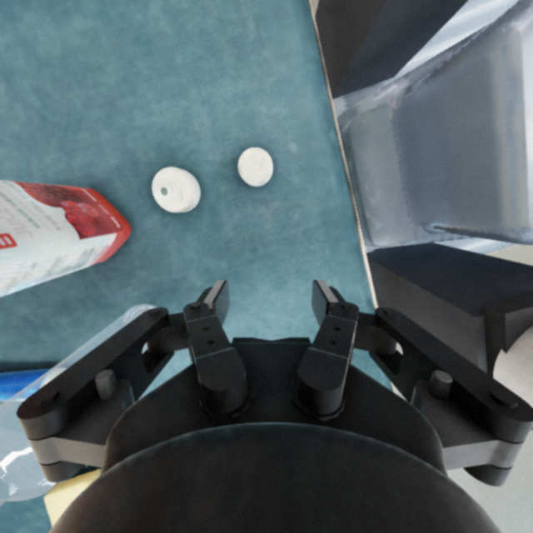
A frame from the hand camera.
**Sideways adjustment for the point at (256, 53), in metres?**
The lateral offset of the point at (256, 53) from the gripper fingertips is 0.012 metres to the left.

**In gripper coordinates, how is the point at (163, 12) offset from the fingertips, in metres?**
The hand-frame displacement from the fingertips to the point at (163, 12) is 0.089 metres to the left, 0.211 metres up and 0.093 metres forward.

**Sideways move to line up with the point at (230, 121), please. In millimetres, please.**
Taken left-right from the claw, the point at (230, 121) is located 37 millimetres to the left.

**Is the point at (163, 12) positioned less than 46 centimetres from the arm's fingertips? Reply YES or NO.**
YES

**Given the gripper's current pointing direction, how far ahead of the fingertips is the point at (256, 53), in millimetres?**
Moving straight along its axis, the tool tip reaches the level of the point at (256, 53) after 92 millimetres.

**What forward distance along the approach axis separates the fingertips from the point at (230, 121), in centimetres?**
In the gripper's forward direction, the gap from the tips to the point at (230, 121) measures 9.1 centimetres.

